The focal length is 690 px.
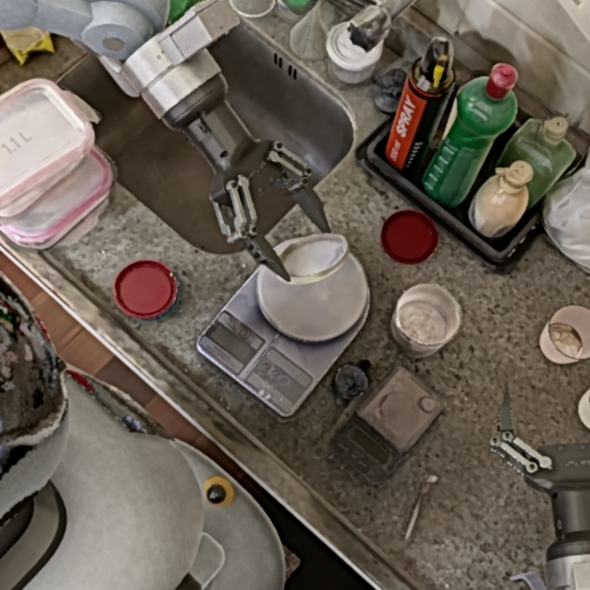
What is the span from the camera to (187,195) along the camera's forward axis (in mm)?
1218

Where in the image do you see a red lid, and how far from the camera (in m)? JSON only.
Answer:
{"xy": [413, 228], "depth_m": 0.978}

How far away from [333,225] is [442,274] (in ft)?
0.549

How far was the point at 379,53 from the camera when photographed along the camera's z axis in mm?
1011

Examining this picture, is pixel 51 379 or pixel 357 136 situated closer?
pixel 51 379

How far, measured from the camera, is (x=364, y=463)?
842mm

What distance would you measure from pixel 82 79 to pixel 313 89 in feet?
1.164

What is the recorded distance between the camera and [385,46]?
3.578 feet

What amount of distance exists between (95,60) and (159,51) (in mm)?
527

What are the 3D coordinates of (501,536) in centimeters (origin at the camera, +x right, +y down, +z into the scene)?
(26.0, 30.4, 83.1)

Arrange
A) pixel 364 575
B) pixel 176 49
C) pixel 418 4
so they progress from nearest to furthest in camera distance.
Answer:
pixel 176 49
pixel 364 575
pixel 418 4

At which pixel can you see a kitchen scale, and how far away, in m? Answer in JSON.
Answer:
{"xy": [267, 351], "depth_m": 0.887}

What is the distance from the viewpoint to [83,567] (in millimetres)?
416

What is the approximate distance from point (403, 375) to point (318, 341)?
118 mm

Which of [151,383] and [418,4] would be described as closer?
[151,383]

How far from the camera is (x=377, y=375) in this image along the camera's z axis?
90.1 centimetres

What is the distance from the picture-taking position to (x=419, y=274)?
956mm

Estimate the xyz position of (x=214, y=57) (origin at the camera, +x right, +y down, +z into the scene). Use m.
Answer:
(-0.137, -0.408, 1.244)

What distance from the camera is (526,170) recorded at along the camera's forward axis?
865mm
